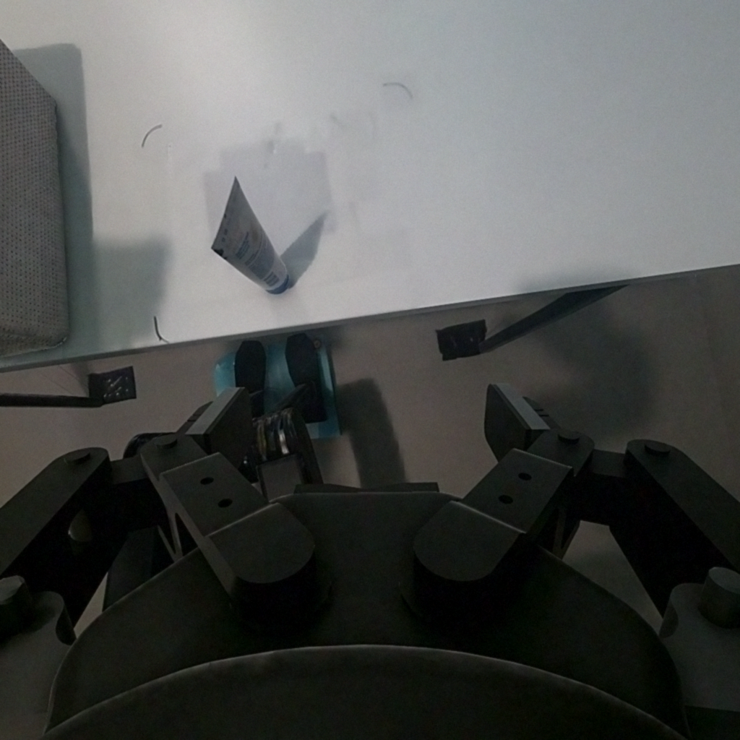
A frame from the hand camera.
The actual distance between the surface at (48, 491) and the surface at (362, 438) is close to 111.8 cm.
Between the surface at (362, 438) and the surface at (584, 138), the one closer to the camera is the surface at (584, 138).
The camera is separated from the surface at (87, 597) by 8.7 cm.
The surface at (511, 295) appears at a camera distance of 45.2 cm.
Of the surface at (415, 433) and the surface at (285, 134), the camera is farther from the surface at (415, 433).
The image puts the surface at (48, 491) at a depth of 8.5 cm.
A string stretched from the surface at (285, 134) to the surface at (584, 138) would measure 34.9 cm.
